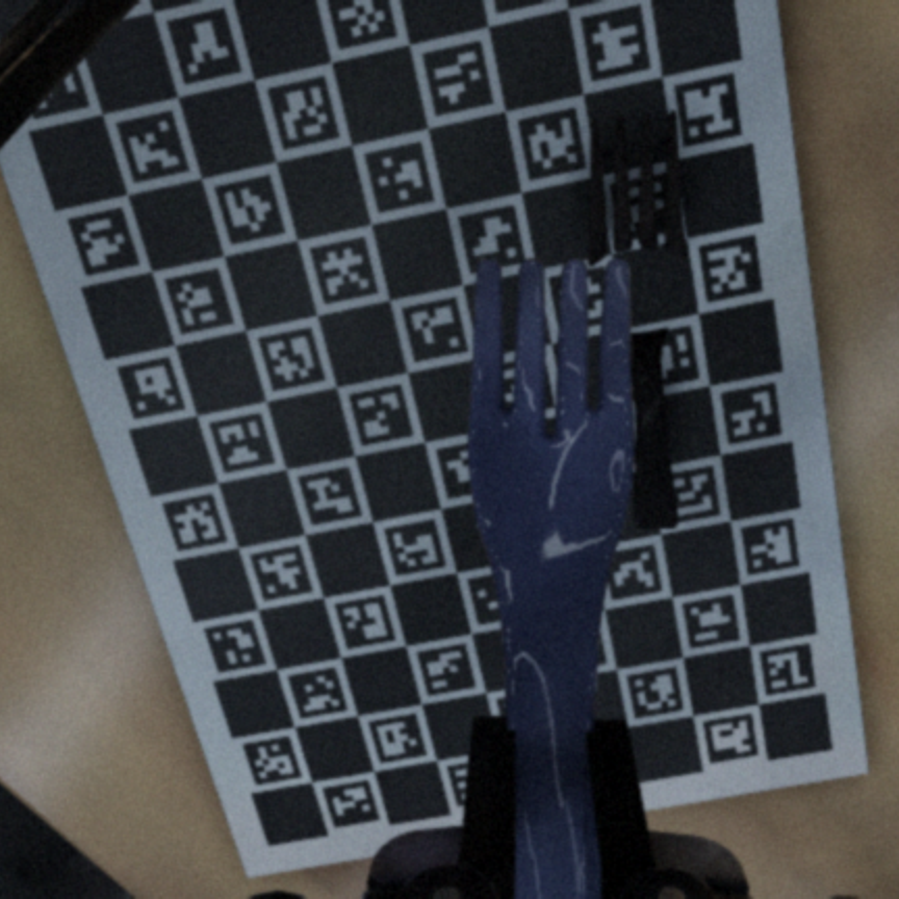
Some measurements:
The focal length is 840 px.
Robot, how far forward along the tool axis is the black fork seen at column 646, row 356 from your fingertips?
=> Roughly 0.095 metres.
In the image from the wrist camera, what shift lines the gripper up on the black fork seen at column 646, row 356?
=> 0.028 metres to the right, 0.060 metres up.
